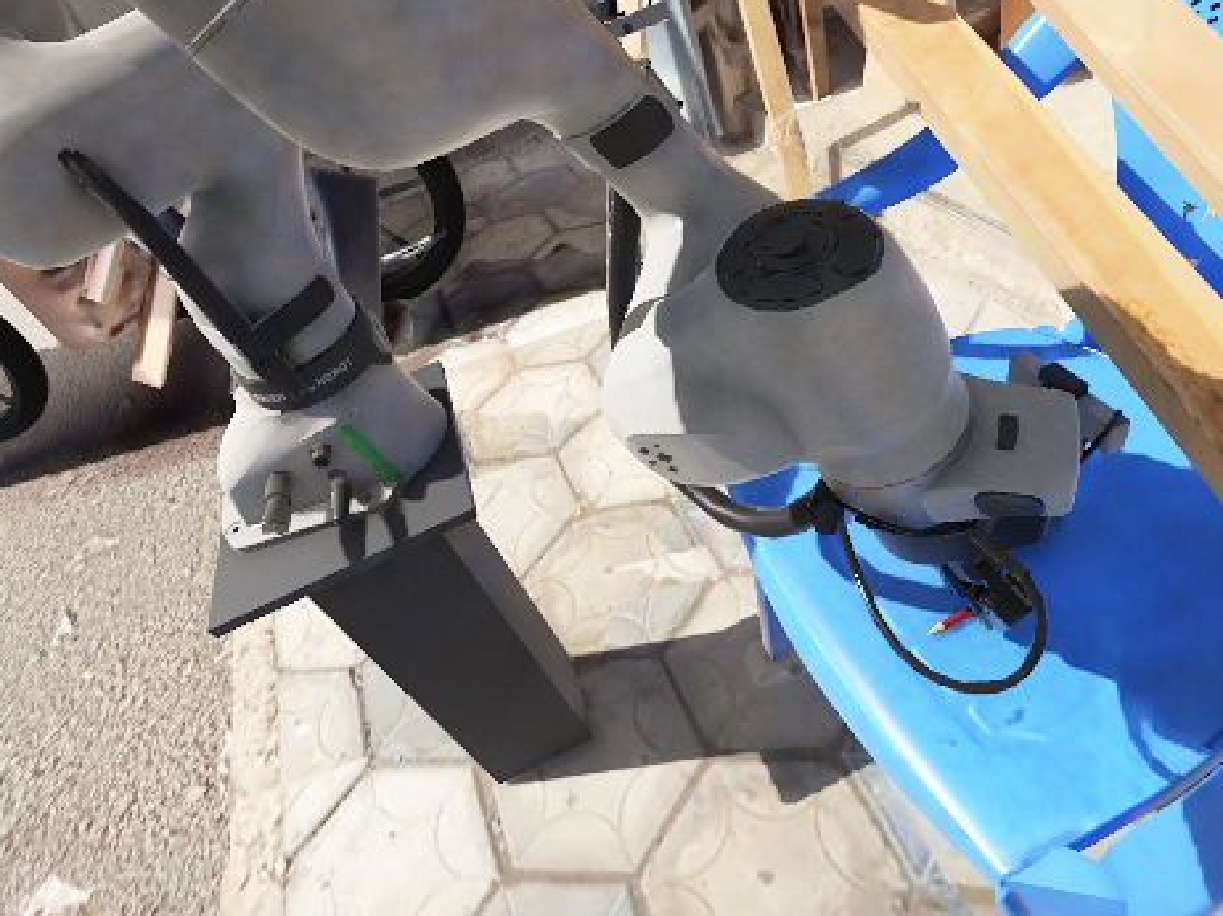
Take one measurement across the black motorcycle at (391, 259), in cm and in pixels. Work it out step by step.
Real size ≈ 36.9 cm
Edge pixels: (384, 188), (399, 341)
Size in the image = sqrt((399 - 384)^2 + (341 - 188)^2) = 154 px
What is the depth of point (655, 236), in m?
0.445
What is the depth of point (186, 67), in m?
0.510
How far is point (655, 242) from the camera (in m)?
0.443
